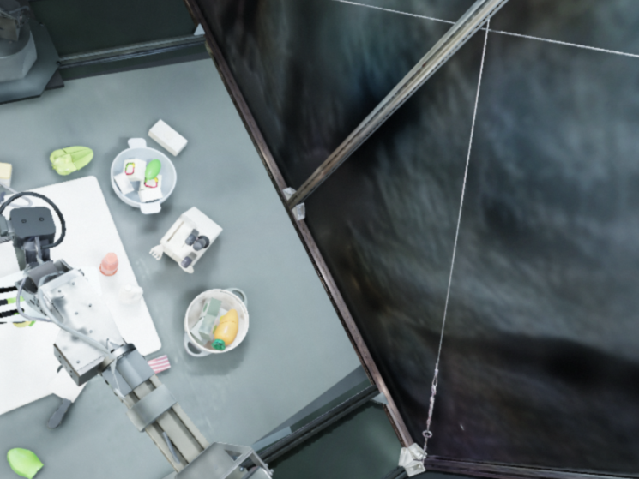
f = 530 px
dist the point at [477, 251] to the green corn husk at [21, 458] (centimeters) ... 77.6
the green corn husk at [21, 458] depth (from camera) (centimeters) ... 84.0
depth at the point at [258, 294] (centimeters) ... 109.1
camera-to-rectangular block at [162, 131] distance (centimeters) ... 108.8
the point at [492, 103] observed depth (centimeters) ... 67.4
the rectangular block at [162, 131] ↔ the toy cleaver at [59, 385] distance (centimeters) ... 51.8
